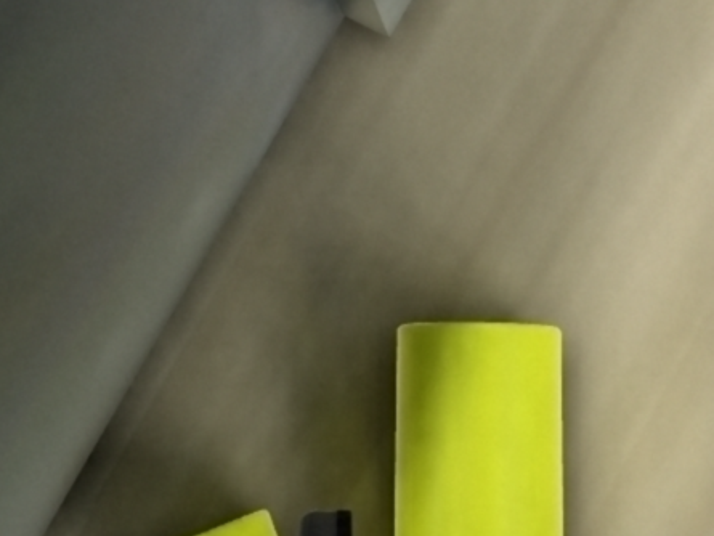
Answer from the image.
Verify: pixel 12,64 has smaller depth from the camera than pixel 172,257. yes
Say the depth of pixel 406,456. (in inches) 8.7 inches
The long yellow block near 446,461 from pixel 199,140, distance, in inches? 2.7 inches
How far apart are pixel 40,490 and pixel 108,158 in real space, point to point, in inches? 3.3 inches
